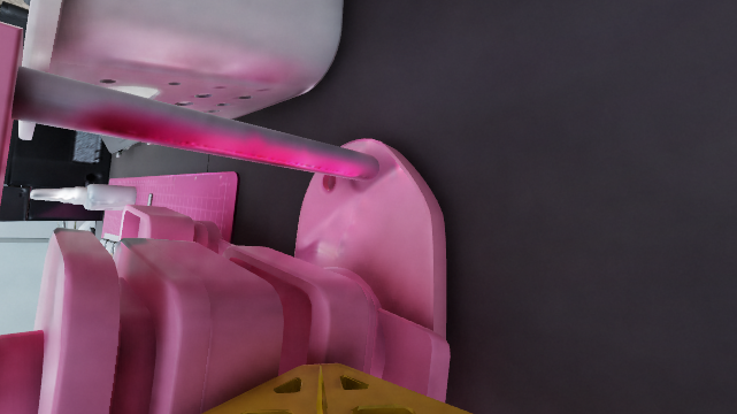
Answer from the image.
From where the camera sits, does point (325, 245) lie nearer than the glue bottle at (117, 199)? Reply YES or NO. YES.
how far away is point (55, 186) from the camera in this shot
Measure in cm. 48.0
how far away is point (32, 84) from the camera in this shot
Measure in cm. 5.5
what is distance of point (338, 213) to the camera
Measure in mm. 151
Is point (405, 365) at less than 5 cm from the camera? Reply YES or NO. NO.
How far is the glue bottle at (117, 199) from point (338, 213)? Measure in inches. 15.0
